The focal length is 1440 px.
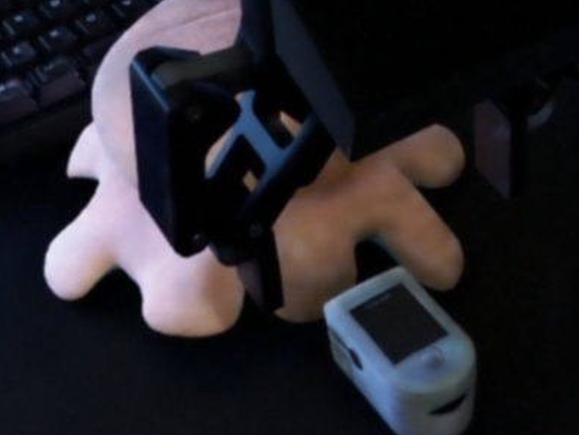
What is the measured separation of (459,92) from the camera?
0.997 feet

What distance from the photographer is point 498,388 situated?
1.773 feet

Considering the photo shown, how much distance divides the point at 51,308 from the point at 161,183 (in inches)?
7.82

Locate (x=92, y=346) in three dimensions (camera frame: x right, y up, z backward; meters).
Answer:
(-0.079, -0.052, -0.576)

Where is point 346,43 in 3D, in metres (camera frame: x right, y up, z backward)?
(0.012, 0.035, -0.296)

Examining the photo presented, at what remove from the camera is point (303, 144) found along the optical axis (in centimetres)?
41.4

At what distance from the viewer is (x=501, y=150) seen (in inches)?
18.90

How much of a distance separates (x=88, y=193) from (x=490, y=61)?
0.37m

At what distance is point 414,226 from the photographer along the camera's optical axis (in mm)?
568

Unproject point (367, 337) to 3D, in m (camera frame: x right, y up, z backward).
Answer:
(0.028, -0.043, -0.519)

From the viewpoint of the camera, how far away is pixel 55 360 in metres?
0.57

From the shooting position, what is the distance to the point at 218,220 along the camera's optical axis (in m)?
0.43

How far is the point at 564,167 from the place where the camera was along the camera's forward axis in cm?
61.9

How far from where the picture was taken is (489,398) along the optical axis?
0.54 m
